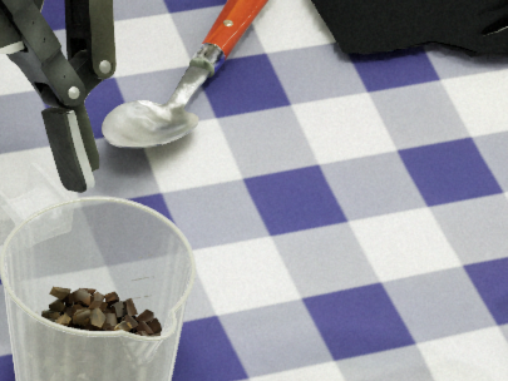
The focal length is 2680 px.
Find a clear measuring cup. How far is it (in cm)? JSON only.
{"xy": [98, 245], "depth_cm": 118.4}
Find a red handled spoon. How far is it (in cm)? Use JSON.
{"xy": [143, 130], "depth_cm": 132.7}
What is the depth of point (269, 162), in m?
1.321
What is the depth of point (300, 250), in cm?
127.7
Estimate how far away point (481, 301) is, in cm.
125.8
